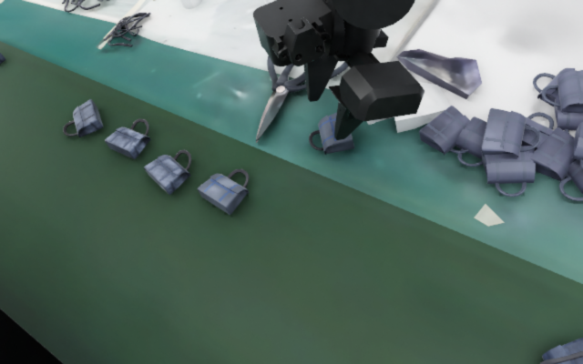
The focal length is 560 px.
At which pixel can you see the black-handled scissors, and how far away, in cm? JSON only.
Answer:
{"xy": [271, 107], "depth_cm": 64.9}

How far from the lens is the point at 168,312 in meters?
0.53

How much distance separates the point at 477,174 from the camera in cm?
54.1

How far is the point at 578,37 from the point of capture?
24.10 inches

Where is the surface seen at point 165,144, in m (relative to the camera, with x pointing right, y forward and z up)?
(-0.151, 0.671, 0.045)

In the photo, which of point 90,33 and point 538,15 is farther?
point 90,33

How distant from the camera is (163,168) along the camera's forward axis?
0.62 metres

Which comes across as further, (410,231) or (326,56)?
(326,56)

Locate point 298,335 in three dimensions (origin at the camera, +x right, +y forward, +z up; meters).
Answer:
(0.006, 0.489, -0.134)

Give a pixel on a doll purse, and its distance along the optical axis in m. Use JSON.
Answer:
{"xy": [341, 146], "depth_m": 0.591}

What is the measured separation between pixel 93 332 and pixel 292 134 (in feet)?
0.95

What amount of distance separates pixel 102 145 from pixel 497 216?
1.538ft

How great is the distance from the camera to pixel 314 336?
48.5cm

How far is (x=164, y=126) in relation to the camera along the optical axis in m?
0.69

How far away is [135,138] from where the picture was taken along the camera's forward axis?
0.66 m

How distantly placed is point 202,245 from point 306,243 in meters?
0.11

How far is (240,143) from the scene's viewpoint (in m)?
0.64

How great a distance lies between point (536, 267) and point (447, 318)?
8.8 cm

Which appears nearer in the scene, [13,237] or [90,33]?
[13,237]
